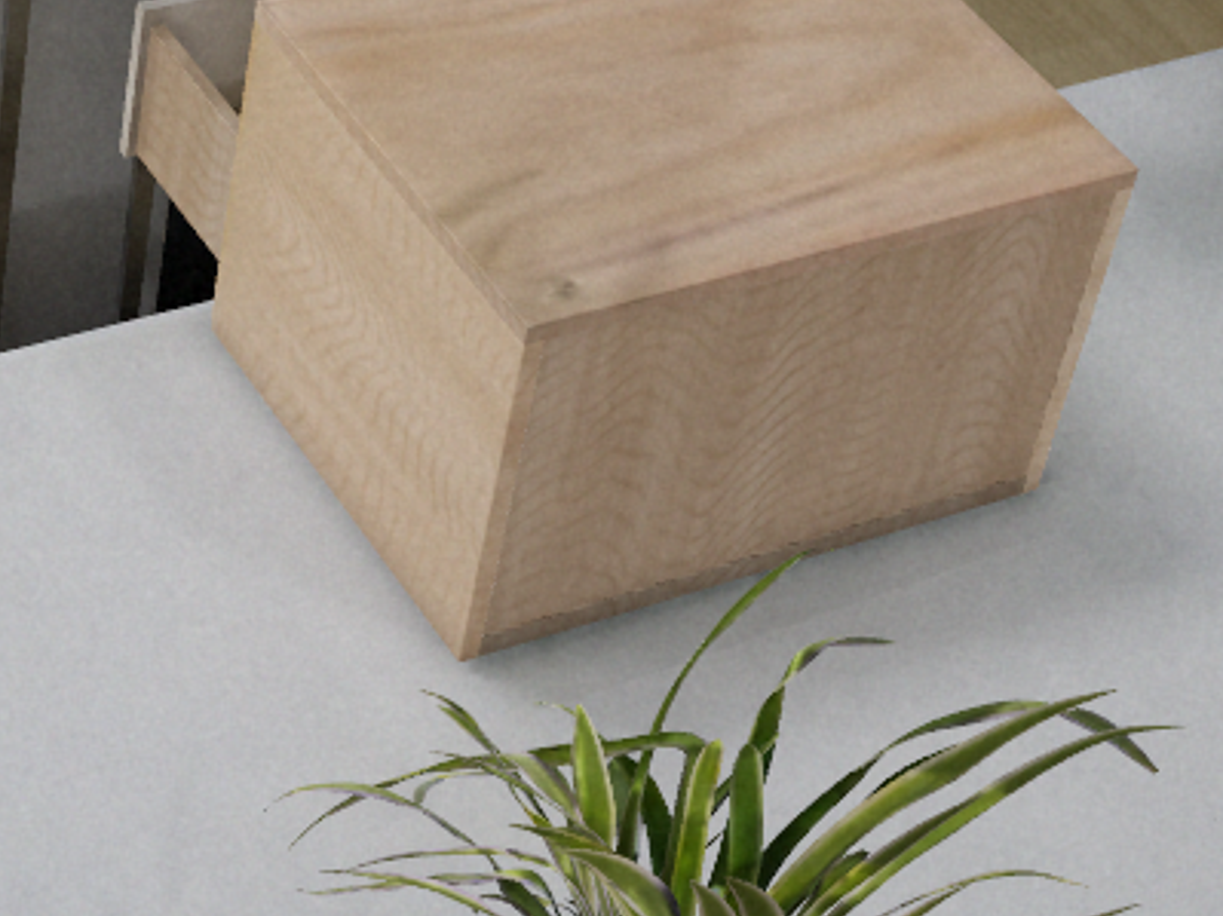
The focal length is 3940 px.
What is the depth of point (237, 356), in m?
2.016
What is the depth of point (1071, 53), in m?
3.684
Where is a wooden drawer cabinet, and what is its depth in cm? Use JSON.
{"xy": [884, 292], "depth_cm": 185.4}
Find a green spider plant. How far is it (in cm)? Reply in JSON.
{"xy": [605, 794], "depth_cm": 148.8}
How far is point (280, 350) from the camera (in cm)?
196.9
